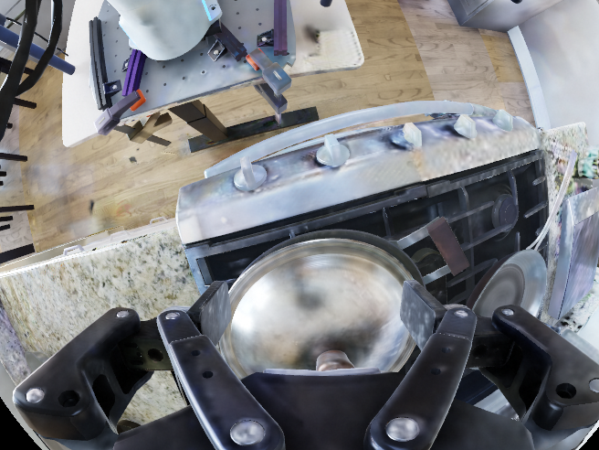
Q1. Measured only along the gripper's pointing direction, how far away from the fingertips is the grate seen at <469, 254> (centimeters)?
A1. 25.5cm.

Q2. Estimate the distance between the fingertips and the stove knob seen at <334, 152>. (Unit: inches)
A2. 9.7in.

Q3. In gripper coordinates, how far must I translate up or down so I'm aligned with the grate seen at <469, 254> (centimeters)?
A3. 6.9cm down.

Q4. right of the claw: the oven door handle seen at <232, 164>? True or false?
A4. False.

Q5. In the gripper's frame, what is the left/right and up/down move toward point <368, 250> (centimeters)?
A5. 6.3cm right; 1.9cm down.

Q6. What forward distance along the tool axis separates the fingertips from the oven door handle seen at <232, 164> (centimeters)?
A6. 29.9cm.

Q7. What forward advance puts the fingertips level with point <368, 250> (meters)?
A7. 0.150m.

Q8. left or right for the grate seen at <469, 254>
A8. Right.

